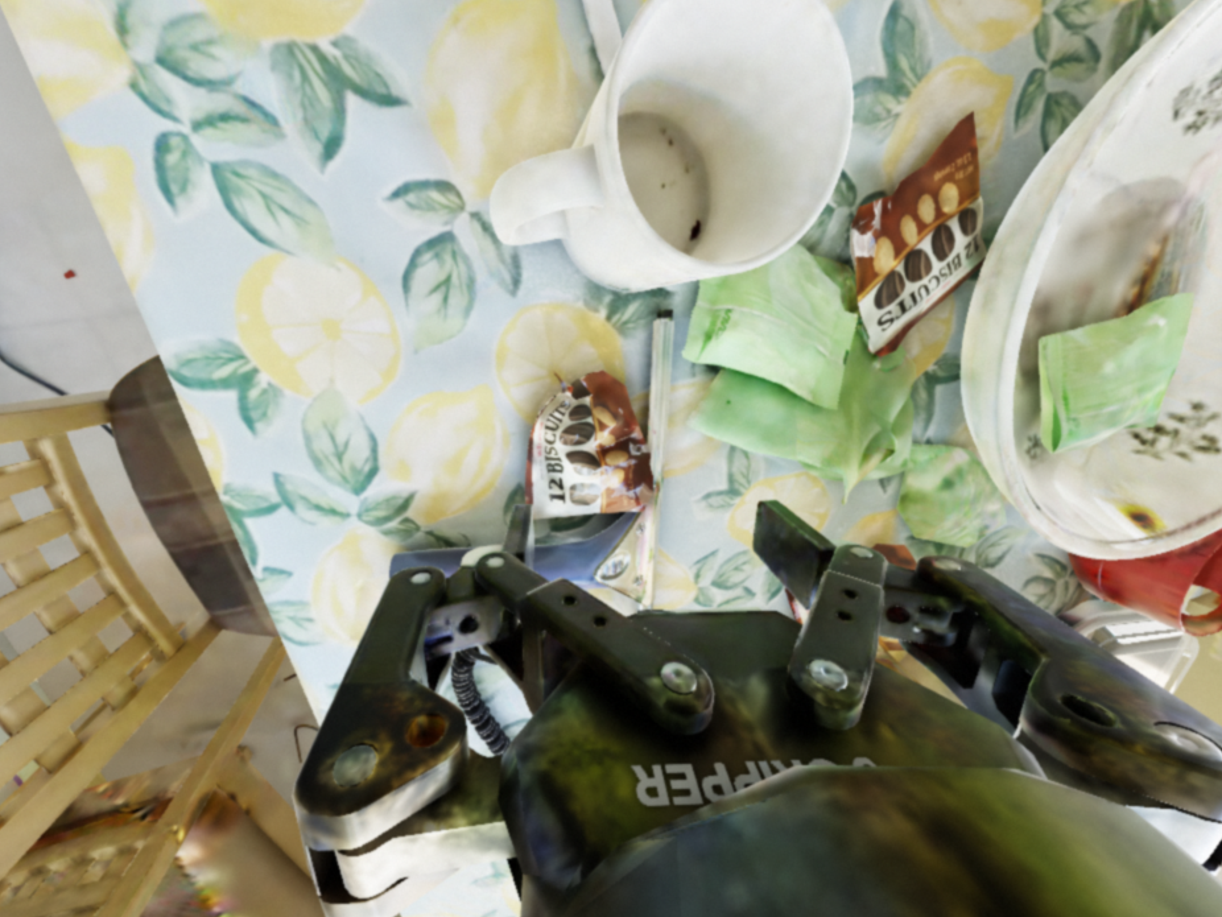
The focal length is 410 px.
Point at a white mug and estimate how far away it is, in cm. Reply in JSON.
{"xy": [686, 144], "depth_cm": 20.5}
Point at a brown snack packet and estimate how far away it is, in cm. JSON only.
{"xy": [597, 458], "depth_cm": 22.2}
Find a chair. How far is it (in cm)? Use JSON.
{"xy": [213, 550], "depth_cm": 52.3}
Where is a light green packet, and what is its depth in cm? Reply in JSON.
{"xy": [744, 322], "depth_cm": 22.3}
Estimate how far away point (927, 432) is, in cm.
30.2
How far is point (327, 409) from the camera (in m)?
0.221
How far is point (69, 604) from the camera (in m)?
0.421
